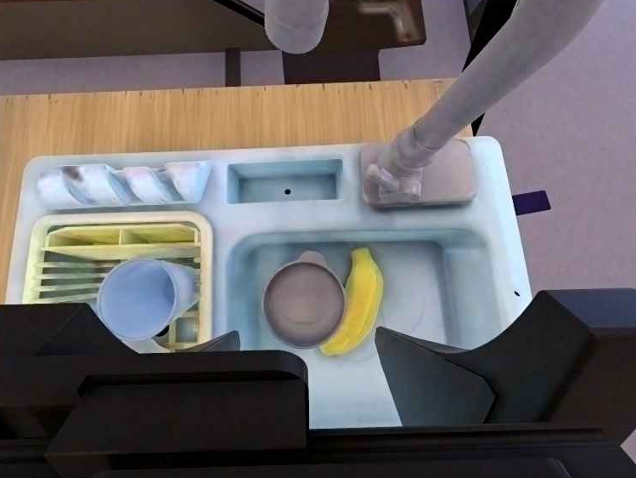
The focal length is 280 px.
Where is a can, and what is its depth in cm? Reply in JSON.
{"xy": [315, 293], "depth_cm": 21.8}
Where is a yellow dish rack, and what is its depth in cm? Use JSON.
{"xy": [152, 245], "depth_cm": 20.7}
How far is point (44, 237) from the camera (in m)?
0.212
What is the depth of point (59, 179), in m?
0.202
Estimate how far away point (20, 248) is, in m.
0.213
